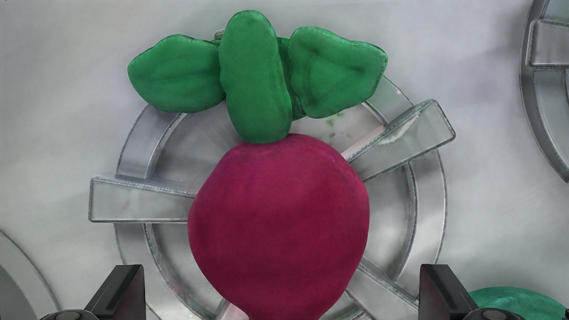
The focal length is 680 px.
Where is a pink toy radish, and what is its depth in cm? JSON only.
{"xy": [283, 240], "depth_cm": 20.5}
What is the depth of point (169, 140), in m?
0.27
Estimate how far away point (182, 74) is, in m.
0.23
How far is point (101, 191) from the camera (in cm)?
24.8
